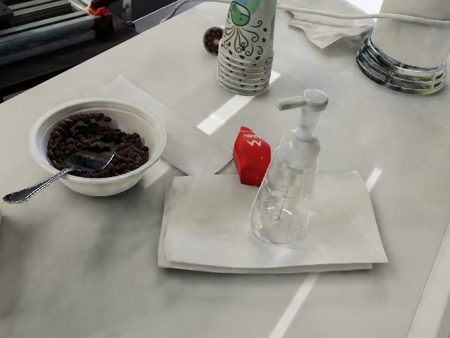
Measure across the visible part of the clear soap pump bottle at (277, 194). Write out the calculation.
Physical span ≈ 6.1 cm
Opposite edges: (259, 187), (310, 207)
Span in pixels = √((310 − 259)² + (207 − 187)²) = 55 px
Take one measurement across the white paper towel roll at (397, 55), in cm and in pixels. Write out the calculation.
Physical span ≈ 15.6 cm
Opposite edges: (357, 52), (446, 60)
Span in pixels = √((446 − 357)² + (60 − 52)²) = 89 px
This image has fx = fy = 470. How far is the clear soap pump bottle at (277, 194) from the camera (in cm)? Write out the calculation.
Depth = focal length × physical span / span in pixels = 470 × 6.1 / 55 = 52.1 cm
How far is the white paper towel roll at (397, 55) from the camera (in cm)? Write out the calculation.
Depth = focal length × physical span / span in pixels = 470 × 15.6 / 89 = 82.4 cm
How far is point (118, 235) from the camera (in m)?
0.52
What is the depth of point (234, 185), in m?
0.59
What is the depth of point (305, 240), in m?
0.55
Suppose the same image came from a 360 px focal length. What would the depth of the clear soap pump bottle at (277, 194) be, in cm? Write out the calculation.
Depth = focal length × physical span / span in pixels = 360 × 6.1 / 55 = 39.9 cm
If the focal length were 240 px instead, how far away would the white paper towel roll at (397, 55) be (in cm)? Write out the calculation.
Depth = focal length × physical span / span in pixels = 240 × 15.6 / 89 = 42.1 cm
